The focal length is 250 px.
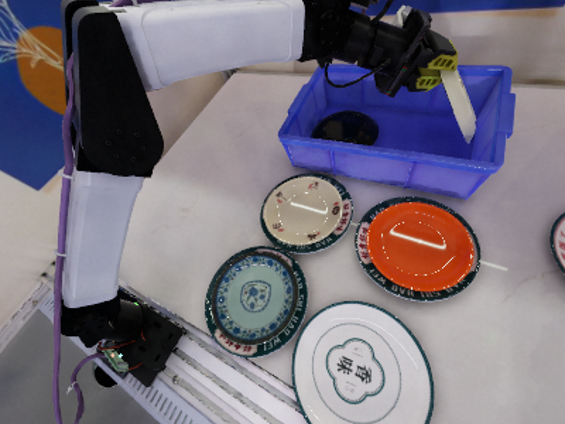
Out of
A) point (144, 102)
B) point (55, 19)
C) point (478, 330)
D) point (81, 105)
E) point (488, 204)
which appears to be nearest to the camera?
point (81, 105)

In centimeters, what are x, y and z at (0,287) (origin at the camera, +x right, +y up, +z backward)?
(-58.7, -15.9, -51.7)

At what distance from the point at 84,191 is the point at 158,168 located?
1.576ft

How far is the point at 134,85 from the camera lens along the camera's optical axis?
0.659 ft

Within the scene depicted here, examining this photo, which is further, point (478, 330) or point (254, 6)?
point (478, 330)

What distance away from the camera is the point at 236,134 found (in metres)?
0.680

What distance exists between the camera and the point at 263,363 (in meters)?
0.372

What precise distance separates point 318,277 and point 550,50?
643 mm

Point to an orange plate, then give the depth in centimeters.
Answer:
[432, 253], 38.2 centimeters

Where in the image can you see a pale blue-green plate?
(267, 280)

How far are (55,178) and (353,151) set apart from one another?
25.04 inches

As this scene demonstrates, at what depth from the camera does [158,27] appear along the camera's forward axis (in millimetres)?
201

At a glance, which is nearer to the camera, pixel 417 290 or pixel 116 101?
pixel 116 101

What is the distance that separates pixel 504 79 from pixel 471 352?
0.442 m

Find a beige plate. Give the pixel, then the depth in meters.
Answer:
(314, 199), 0.490 meters

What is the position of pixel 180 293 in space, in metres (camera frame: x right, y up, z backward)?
(-0.195, -0.157, -0.470)

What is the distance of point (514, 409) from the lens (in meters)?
0.282

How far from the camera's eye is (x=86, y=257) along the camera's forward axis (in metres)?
0.285

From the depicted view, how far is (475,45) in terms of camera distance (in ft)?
1.755

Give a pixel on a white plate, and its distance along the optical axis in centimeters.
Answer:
(362, 376), 32.8 centimeters

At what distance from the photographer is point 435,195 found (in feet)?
1.464
